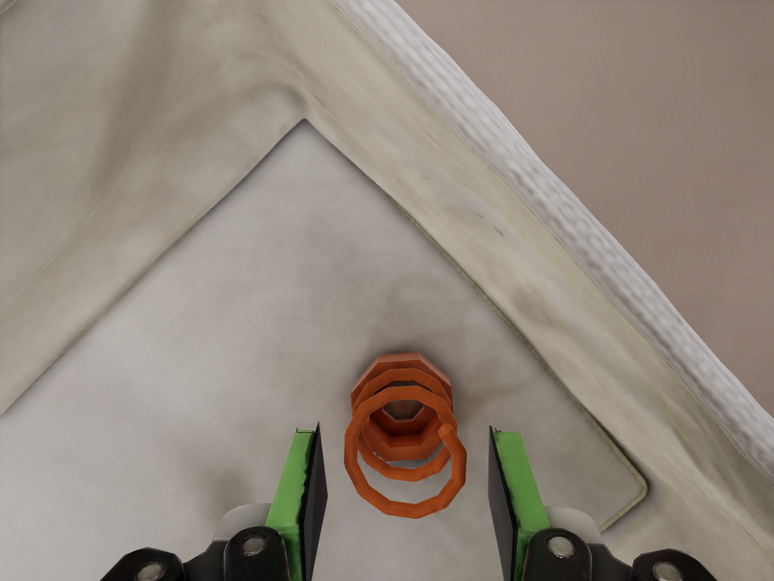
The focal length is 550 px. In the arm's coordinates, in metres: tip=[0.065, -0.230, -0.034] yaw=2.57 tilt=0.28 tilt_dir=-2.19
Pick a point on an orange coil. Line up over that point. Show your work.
Orange coil: pixel (366, 396)
Going straight down, the gripper lands at: (405, 398)
Gap right in the image ≈ -0.013 m
Gap up in the image ≈ 0.009 m
Image right, in the arm's axes = (cos(yaw), sin(yaw)) = (cos(2.57), sin(2.57)) = (-0.841, 0.541)
Image up, in the arm's axes = (-sin(yaw), cos(yaw)) = (-0.541, -0.841)
Move = gap right × image right + gap up × image up = -0.013 × (-0.841, 0.541) + 0.009 × (-0.541, -0.841) = (0.006, -0.015) m
New position = tip + move = (0.065, -0.230) + (0.006, -0.015) = (0.071, -0.245) m
Distance to move = √(0.006² + (-0.015)²) = 0.016 m
Lined up already (within 0.02 m)? 0.016 < 0.02, so yes
